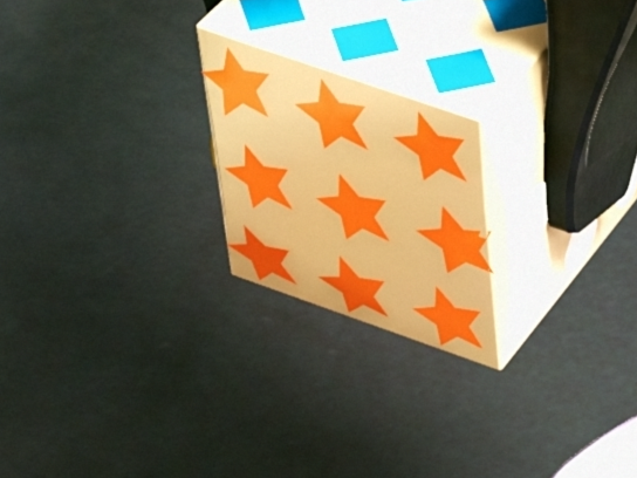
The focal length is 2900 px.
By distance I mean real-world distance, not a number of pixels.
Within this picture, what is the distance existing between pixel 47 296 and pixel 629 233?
145 mm

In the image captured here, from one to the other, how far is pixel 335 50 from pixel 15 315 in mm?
252

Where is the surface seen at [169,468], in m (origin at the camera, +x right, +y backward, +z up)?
(-0.034, -0.669, -0.053)

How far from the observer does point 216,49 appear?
0.49 metres

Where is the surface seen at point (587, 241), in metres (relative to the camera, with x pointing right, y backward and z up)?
(0.047, -0.511, -0.001)

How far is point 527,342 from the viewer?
0.69 metres

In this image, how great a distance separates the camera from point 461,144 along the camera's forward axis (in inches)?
18.35

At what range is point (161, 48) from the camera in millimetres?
788

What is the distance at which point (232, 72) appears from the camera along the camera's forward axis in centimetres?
48.6

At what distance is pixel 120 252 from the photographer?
72.7 cm

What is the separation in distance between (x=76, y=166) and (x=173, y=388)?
8.9cm

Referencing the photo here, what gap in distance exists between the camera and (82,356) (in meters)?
0.70

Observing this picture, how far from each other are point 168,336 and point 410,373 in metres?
0.06

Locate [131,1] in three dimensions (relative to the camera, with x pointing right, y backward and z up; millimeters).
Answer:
(-52, -805, 66)

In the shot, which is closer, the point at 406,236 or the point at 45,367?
the point at 406,236

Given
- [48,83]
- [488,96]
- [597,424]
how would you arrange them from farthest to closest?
1. [48,83]
2. [597,424]
3. [488,96]

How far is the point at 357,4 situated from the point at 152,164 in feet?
0.89

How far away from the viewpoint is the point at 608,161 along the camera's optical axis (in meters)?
0.49

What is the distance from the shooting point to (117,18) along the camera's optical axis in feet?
2.62

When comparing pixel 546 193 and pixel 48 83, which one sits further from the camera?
pixel 48 83

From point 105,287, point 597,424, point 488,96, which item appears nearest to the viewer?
point 488,96

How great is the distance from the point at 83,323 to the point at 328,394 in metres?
0.07

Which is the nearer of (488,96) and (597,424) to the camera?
(488,96)
